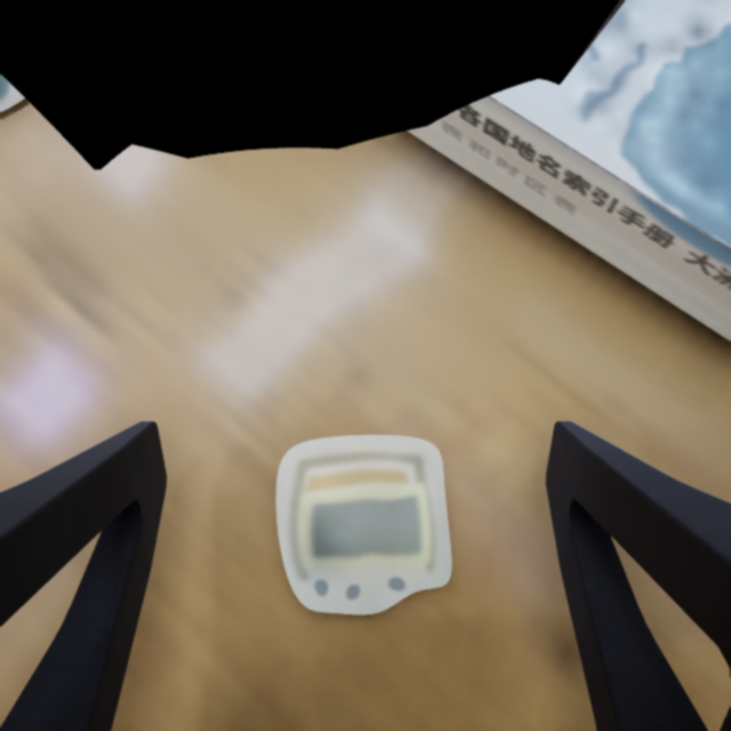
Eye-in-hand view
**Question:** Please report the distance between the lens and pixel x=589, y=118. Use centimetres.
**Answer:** 13

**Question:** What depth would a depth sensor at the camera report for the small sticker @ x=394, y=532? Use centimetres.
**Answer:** 15

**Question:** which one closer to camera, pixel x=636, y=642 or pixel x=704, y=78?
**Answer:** pixel x=636, y=642

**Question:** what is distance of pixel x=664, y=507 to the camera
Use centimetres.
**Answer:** 8

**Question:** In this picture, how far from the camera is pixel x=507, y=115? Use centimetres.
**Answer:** 13

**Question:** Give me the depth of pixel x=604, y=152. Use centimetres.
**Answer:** 13

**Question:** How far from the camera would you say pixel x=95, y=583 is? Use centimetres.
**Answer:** 11

